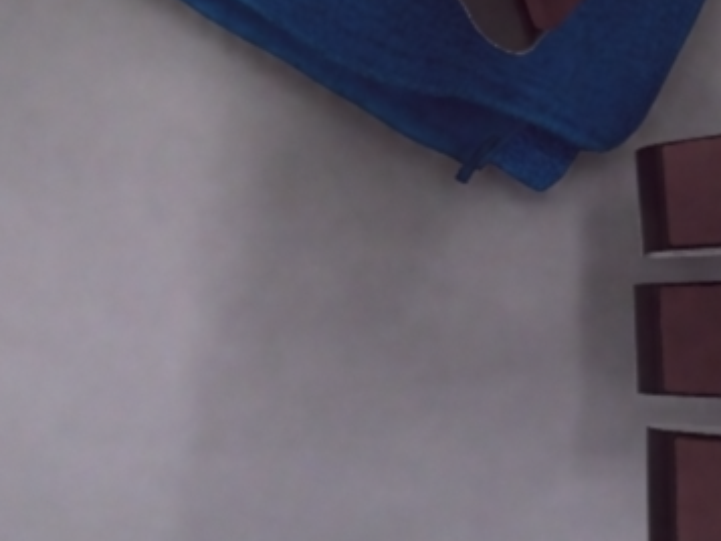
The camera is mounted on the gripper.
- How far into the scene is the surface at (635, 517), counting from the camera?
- 182 millimeters
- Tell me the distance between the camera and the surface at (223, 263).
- 194 millimeters
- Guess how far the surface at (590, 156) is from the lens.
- 179 millimeters
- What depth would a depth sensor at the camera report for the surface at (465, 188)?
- 184 millimeters
